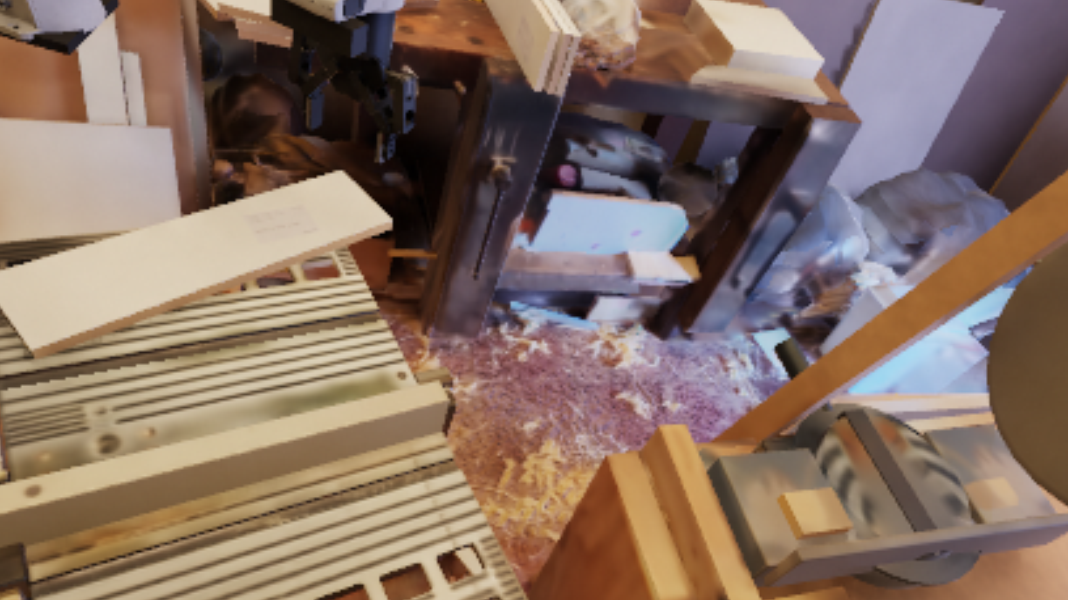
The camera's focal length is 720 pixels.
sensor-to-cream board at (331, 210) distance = 0.920 meters
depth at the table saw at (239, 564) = 0.636 meters
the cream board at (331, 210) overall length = 0.432 meters
